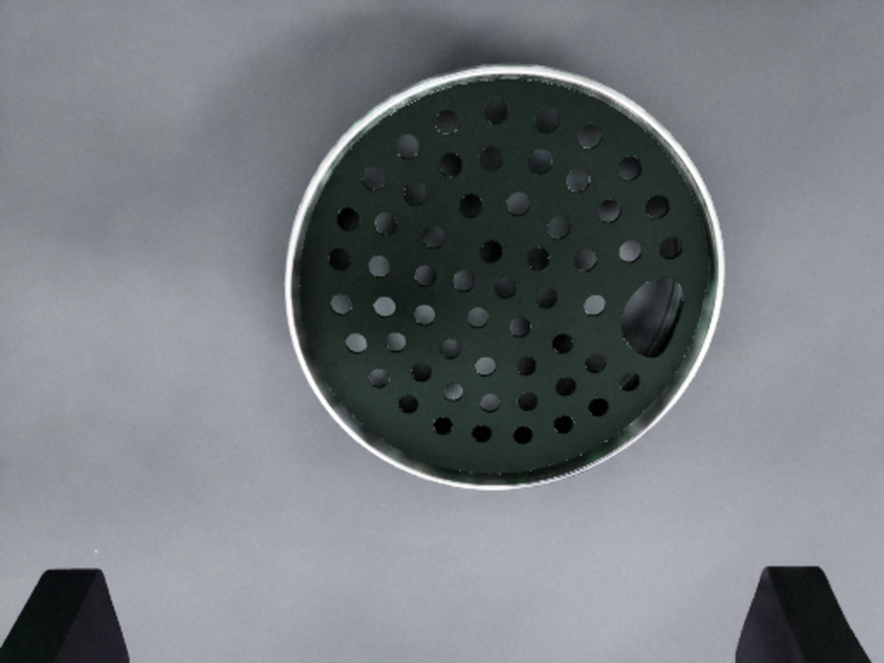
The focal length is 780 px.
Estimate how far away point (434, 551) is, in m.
0.224
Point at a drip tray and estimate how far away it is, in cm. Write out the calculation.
Position in the image: (700, 344)
Endpoints: (347, 432), (657, 121)
Apparent size = sqrt((657 - 347)**2 + (432 - 121)**2) = 439 px
Physical size ~ 9.1 cm
Depth = focal length * physical size / apparent size = 780 * 9.1 / 439 = 16.2 cm
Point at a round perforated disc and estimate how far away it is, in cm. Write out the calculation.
Position in the image: (561, 278)
Endpoints: (300, 276), (706, 276)
Apparent size = 706 - 300 = 406 px
Physical size ~ 8.3 cm
Depth = focal length * physical size / apparent size = 780 * 8.3 / 406 = 15.9 cm
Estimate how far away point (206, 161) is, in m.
0.185
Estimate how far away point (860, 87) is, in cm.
17.7
